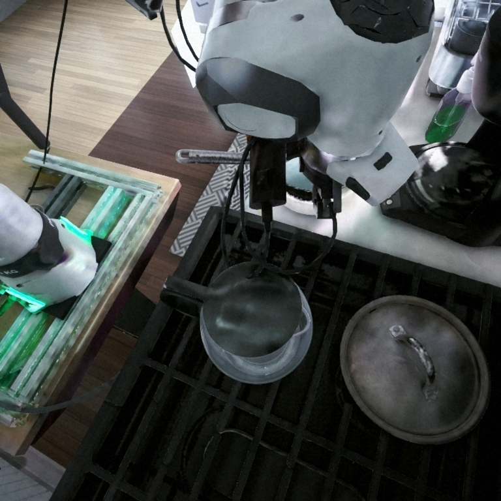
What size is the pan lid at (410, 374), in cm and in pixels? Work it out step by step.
Real span ≈ 19.3 cm
Endpoints: (368, 417), (462, 322)
Apparent span = √((462 − 368)² + (417 − 322)²) = 134 px
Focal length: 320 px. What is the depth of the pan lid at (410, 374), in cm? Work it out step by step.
Distance = focal length × real span ÷ apparent span = 320 × 19.3 ÷ 134 = 46.1 cm
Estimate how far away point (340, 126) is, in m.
0.268
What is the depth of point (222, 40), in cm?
23.9
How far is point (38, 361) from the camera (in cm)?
57.2
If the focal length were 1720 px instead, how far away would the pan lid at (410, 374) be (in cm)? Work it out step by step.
Distance = focal length × real span ÷ apparent span = 1720 × 19.3 ÷ 134 = 247.7 cm
